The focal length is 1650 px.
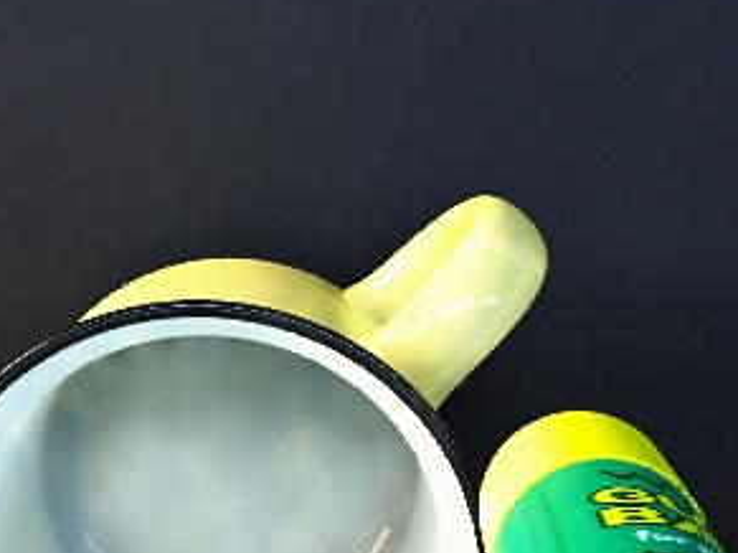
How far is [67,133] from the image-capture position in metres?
0.341

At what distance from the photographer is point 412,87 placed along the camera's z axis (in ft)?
1.117

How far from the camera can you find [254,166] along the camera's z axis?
1.124 ft

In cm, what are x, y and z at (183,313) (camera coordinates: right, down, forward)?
(-2.9, 0.6, 25.9)

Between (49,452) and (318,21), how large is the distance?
0.342 feet

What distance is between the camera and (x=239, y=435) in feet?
1.128

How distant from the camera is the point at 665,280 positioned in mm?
348

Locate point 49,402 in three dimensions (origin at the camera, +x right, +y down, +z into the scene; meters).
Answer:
(-0.064, 0.025, 0.330)

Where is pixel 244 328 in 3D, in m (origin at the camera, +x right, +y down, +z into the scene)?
(-0.020, 0.008, 0.263)

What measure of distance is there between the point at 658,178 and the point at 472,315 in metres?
0.089

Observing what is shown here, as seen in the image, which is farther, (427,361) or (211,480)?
(211,480)

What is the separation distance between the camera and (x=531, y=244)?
28.3cm

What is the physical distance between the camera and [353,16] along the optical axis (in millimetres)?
338

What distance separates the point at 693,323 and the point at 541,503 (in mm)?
144

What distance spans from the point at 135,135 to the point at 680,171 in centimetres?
11.4

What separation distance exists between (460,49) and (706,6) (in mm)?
51

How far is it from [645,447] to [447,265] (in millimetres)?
54

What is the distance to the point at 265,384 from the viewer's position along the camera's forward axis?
1.123 ft

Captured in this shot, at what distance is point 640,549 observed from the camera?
18.4 cm
